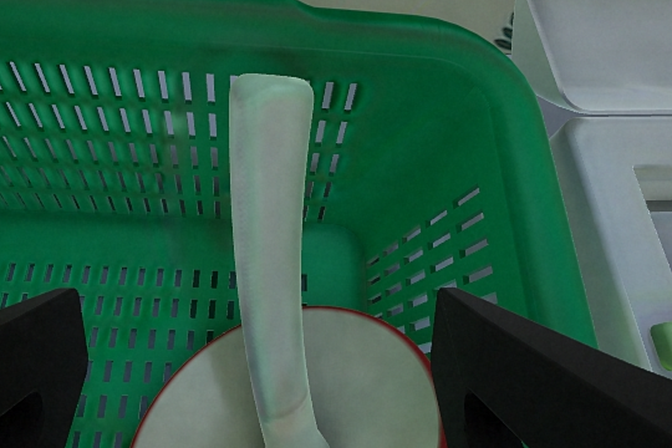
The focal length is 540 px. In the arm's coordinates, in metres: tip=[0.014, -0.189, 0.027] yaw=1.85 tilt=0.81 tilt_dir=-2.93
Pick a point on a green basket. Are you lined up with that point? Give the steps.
Green basket: at (447, 122)
Where the gripper would land if lowered vertically: (251, 371)
Error right in the image ≈ 0.057 m
Error up in the image ≈ 0.069 m
Image right, in the arm's axes = (cos(yaw), sin(yaw)) = (cos(1.85), sin(1.85)) = (-0.276, 0.961)
Image up, in the arm's axes = (-sin(yaw), cos(yaw)) = (-0.961, -0.276)
Move = error right · image right + error up · image up = 0.057 · (-0.276, 0.961) + 0.069 · (-0.961, -0.276) = (-0.082, 0.036) m
Target = tip + move = (0.014, -0.189) + (-0.082, 0.036) = (-0.068, -0.153) m
Length of the move = √((-0.082)² + 0.036²) = 0.090 m
Lined up (within 0.02 m)? 0.090 ≥ 0.02, so no
